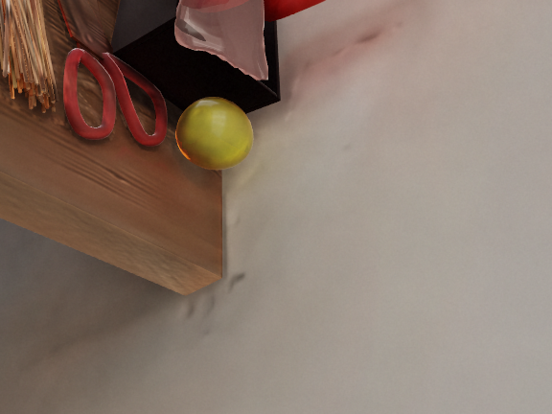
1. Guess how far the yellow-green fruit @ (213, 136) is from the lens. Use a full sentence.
The camera's distance to the yellow-green fruit @ (213, 136) comes out to 41 cm.
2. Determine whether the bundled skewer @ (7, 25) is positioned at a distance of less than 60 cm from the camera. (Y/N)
Y
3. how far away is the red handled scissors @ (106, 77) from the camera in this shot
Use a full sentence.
Seen from the camera, the red handled scissors @ (106, 77) lie at a depth of 39 cm.
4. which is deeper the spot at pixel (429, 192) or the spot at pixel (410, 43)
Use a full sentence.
Of the spot at pixel (429, 192) and the spot at pixel (410, 43), the camera is farther from the spot at pixel (410, 43).
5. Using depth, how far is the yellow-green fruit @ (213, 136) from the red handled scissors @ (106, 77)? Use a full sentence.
The distance separating the yellow-green fruit @ (213, 136) and the red handled scissors @ (106, 77) is roughly 9 cm.
